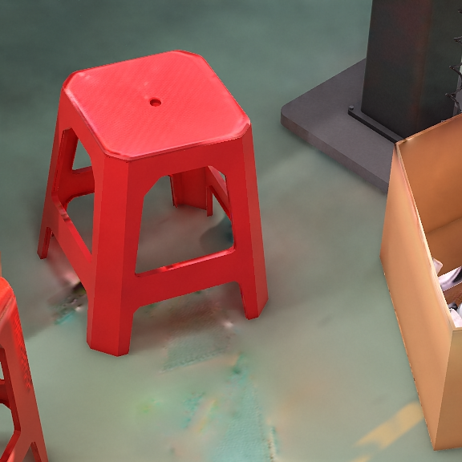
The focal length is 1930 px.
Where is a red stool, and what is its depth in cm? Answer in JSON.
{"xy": [169, 91], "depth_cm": 371.0}
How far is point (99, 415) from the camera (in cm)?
367.6
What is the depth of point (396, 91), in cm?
423.0
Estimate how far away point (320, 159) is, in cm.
429.7
